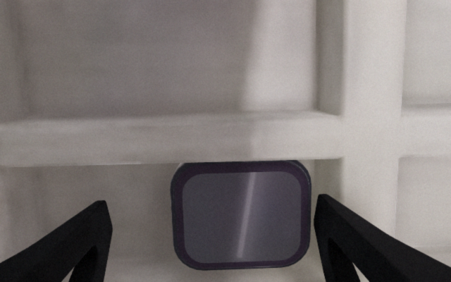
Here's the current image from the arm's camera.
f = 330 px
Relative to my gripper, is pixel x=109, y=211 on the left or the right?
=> Left.
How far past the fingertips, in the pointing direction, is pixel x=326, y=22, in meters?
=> 0.03 meters.
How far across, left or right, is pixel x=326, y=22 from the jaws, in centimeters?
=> Right: 4 centimeters.
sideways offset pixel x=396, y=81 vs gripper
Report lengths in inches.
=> Right: 2 inches.
